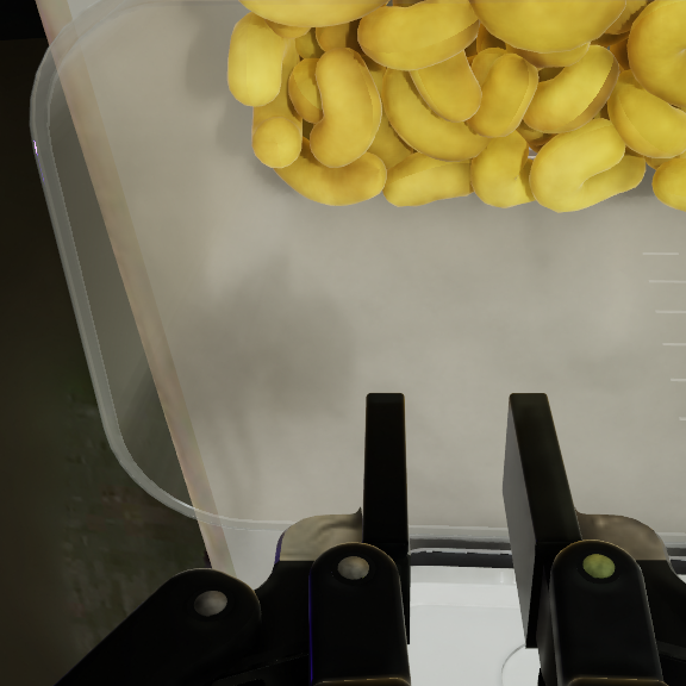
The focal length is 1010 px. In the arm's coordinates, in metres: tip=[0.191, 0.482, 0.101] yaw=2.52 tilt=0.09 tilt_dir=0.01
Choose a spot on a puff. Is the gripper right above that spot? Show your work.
Puff: at (355, 130)
Spot straight below the gripper: (466, 159)
Gap right in the picture ~ -0.028 m
Gap up in the picture ~ 0.013 m
Picture right, in the arm's axes = (cos(yaw), sin(yaw)) = (cos(2.52), sin(2.52)) = (-0.813, 0.582)
Picture up, in the arm's axes = (-sin(yaw), cos(yaw)) = (-0.582, -0.813)
Move = gap right * picture right + gap up * picture up = -0.028 * (-0.813, 0.582) + 0.013 * (-0.582, -0.813) = (0.015, -0.027) m
New position = tip + move = (0.191, 0.482) + (0.015, -0.027) = (0.206, 0.455) m
Length of the move = sqrt(0.015**2 + (-0.027)**2) = 0.031 m
Lined up (within 0.02 m)? 0.031 >= 0.02, so no
